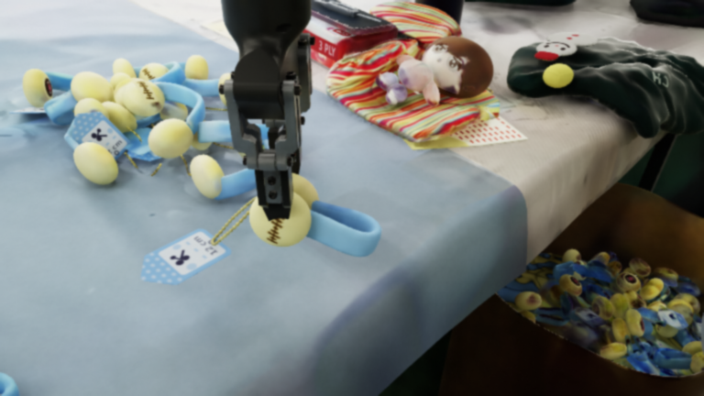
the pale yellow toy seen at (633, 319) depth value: 35.5in
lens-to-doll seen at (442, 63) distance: 29.8in
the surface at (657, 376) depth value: 30.5in
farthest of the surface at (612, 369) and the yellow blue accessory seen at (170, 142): The surface at (612, 369)
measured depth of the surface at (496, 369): 37.5in
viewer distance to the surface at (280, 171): 13.6in
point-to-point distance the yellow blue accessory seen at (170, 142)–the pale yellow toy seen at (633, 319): 29.1in
